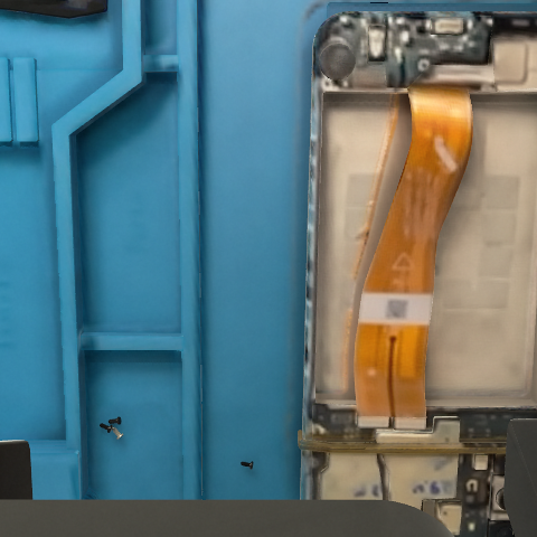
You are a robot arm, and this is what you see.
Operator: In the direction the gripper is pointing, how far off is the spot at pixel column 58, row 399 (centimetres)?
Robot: 11.4 centimetres.
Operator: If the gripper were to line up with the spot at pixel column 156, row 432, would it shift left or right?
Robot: Left.
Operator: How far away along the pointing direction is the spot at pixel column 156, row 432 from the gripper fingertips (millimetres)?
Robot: 115 millimetres.
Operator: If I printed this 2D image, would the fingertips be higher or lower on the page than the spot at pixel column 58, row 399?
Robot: Lower.
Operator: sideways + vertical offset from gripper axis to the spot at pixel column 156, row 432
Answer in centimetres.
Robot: 3.3 centimetres to the left, 4.0 centimetres down.
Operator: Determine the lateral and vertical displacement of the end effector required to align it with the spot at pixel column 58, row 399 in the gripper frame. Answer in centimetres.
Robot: 6.3 centimetres to the left, 2.9 centimetres down.
